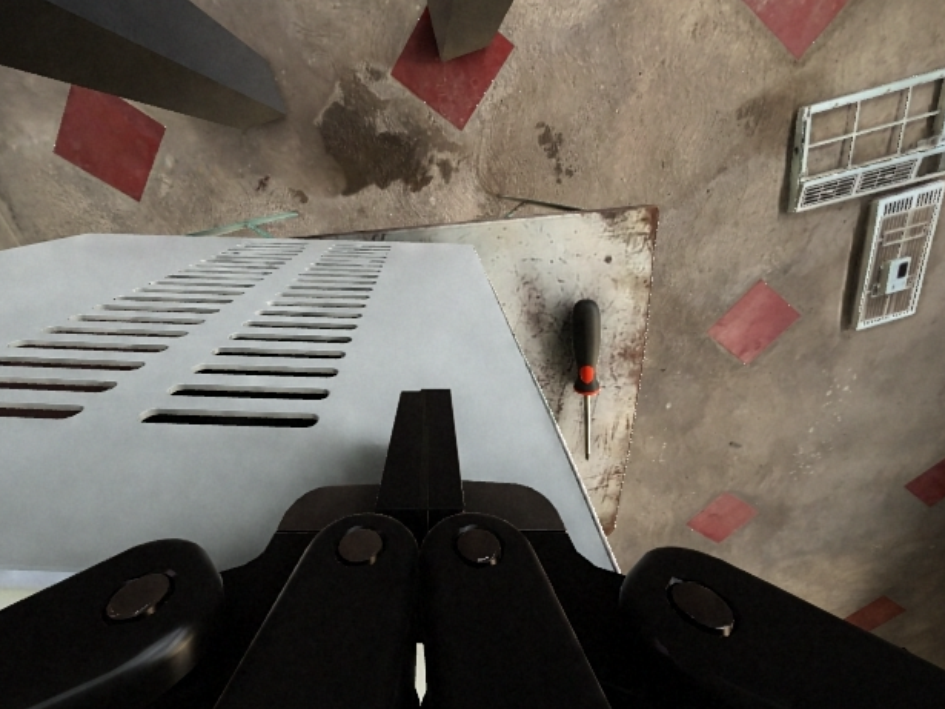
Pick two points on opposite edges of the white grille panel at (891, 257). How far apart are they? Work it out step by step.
Real size ≈ 45.2 cm
Edge pixels: (875, 325), (908, 189)
Size in pixels = √((908 - 875)² + (325 - 189)²) = 140 px
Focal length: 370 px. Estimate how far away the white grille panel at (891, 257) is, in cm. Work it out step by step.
Distance = focal length · real size / size in pixels = 370 · 45.2 / 140 = 119.5 cm
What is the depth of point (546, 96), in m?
1.007
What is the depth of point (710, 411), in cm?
144.1
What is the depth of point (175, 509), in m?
0.077
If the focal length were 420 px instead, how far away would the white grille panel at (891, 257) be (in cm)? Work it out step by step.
Distance = focal length · real size / size in pixels = 420 · 45.2 / 140 = 135.6 cm
